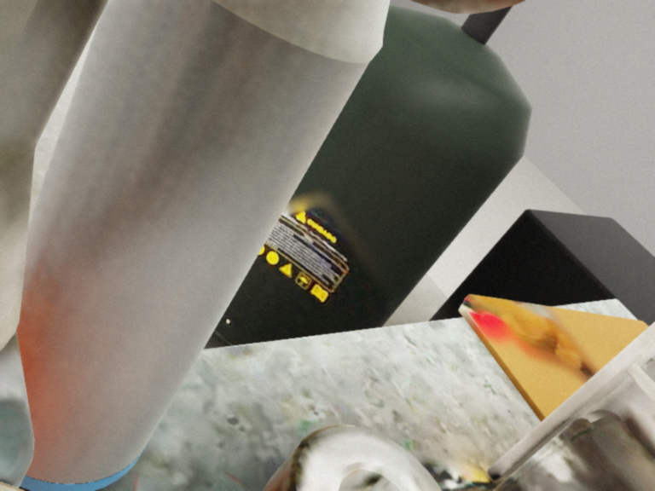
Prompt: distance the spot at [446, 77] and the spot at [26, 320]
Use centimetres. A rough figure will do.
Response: 90

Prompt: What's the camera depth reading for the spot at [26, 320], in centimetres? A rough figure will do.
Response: 18

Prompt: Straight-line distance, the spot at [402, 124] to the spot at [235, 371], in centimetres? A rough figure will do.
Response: 78

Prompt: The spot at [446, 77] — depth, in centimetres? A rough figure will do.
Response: 100

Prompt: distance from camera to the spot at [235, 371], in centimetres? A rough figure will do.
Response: 29

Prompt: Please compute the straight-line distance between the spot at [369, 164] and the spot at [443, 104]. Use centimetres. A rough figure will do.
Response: 15

